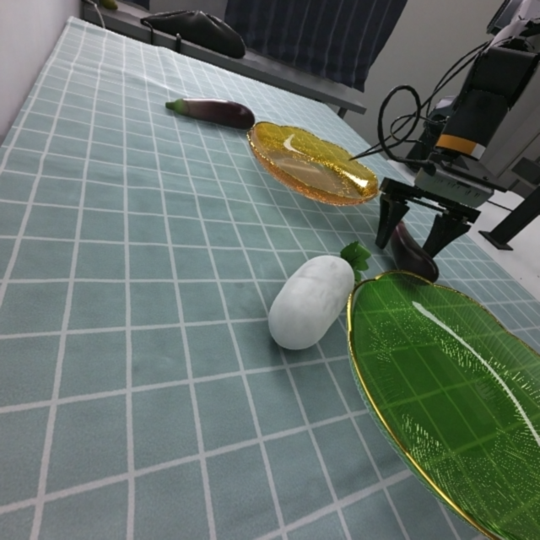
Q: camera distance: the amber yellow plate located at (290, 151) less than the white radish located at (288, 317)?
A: no
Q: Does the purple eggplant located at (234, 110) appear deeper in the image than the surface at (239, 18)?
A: no
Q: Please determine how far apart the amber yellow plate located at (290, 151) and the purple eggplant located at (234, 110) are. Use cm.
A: around 12.9 cm
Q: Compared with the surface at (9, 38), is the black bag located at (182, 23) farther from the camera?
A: yes
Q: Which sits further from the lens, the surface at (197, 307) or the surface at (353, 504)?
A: the surface at (197, 307)
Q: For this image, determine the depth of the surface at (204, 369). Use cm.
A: around 22.3 cm
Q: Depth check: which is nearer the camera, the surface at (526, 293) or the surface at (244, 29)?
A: the surface at (526, 293)
